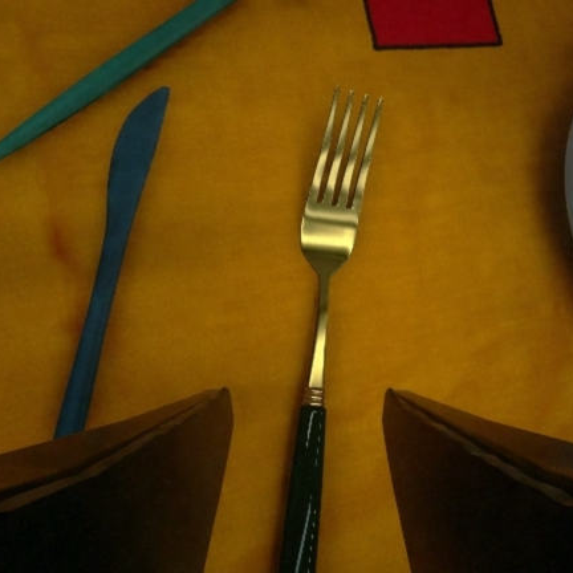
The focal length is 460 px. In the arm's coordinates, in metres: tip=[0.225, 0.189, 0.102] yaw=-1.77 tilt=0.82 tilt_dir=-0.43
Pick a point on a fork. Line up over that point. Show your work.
Fork: at (300, 529)
Going straight down, the gripper lands at: (259, 372)
Error right in the picture ≈ 0.014 m
Error up in the picture ≈ -0.055 m
Picture right, in the arm's axes = (cos(yaw), sin(yaw)) = (cos(-1.77), sin(-1.77)) = (-0.198, -0.980)
Picture up, in the arm's axes = (-sin(yaw), cos(yaw)) = (0.980, -0.198)
Move = error right × picture right + error up × picture up = 0.014 × (-0.198, -0.980) + (-0.055) × (0.980, -0.198) = (-0.057, -0.003) m
Target = tip + move = (0.225, 0.189) + (-0.057, -0.003) = (0.168, 0.186) m
Distance to move = √((-0.057)² + (-0.003)²) = 0.057 m
Already lined up (within 0.02 m)? 0.057 ≥ 0.02, so no
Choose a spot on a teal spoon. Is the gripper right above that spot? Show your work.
Teal spoon: at (142, 57)
Going straight down, the gripper lands at: (259, 372)
Error right in the picture ≈ -0.049 m
Error up in the picture ≈ 0.121 m
Picture right, in the arm's axes = (cos(yaw), sin(yaw)) = (cos(-1.77), sin(-1.77)) = (-0.198, -0.980)
Picture up, in the arm's axes = (-sin(yaw), cos(yaw)) = (0.980, -0.198)
Move = error right × picture right + error up × picture up = -0.049 × (-0.198, -0.980) + 0.121 × (0.980, -0.198) = (0.128, 0.024) m
Target = tip + move = (0.225, 0.189) + (0.128, 0.024) = (0.353, 0.213) m
Distance to move = √(0.128² + 0.024²) = 0.130 m
Lined up (within 0.02 m)? 0.130 ≥ 0.02, so no
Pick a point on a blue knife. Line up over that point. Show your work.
Blue knife: at (150, 112)
Going straight down, the gripper lands at: (259, 372)
Error right in the picture ≈ -0.045 m
Error up in the picture ≈ 0.101 m
Picture right, in the arm's axes = (cos(yaw), sin(yaw)) = (cos(-1.77), sin(-1.77)) = (-0.198, -0.980)
Picture up, in the arm's axes = (-sin(yaw), cos(yaw)) = (0.980, -0.198)
Move = error right × picture right + error up × picture up = -0.045 × (-0.198, -0.980) + 0.101 × (0.980, -0.198) = (0.108, 0.024) m
Target = tip + move = (0.225, 0.189) + (0.108, 0.024) = (0.333, 0.213) m
Distance to move = √(0.108² + 0.024²) = 0.111 m
Already lined up (within 0.02 m)? 0.111 ≥ 0.02, so no
